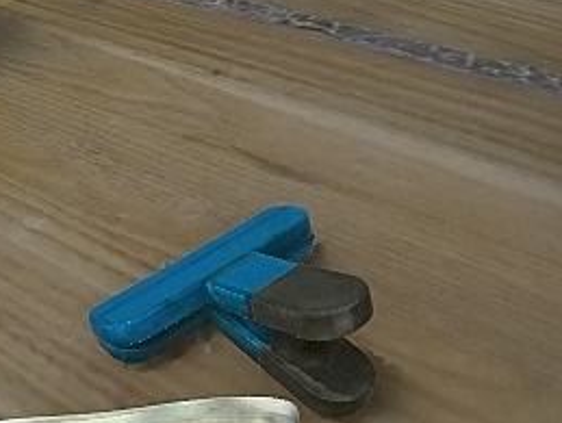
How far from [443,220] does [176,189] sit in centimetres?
9.2

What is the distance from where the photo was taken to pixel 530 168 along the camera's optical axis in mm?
282

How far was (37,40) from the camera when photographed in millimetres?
335

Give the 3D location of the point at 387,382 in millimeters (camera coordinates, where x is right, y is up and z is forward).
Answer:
(27, -46, 195)

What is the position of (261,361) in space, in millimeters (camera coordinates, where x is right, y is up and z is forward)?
(-6, -40, 189)

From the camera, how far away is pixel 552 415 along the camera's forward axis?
194 millimetres

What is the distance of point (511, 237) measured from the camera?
0.25 meters

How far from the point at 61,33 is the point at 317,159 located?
15.8 centimetres

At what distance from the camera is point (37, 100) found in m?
0.29

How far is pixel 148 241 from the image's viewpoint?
22.8 centimetres

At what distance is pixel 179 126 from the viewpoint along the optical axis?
0.930 feet

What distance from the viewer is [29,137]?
26.8cm

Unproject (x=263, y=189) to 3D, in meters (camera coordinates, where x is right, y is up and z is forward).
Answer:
(-0.007, 0.008, 0.256)

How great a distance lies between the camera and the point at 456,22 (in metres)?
0.38

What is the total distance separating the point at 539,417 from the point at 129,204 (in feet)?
0.45
